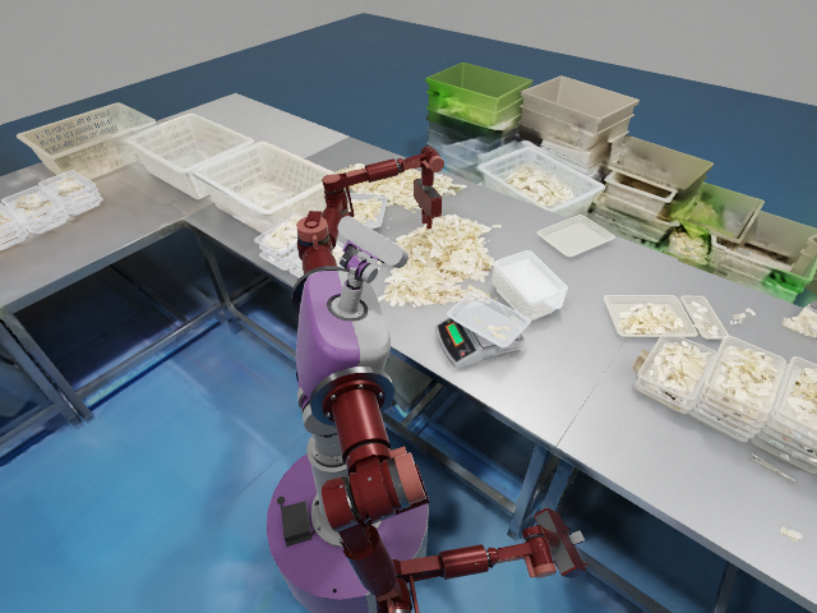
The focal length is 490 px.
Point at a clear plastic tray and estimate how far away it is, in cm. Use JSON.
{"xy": [490, 309], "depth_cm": 167.9}
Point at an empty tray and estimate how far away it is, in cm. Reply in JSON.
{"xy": [563, 239], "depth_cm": 211.4}
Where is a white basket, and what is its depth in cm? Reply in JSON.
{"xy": [158, 166], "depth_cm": 241.4}
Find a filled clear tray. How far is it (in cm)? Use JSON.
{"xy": [687, 349], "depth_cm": 153.8}
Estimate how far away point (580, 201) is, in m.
2.384
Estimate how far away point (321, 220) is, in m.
1.362
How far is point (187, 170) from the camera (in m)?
2.211
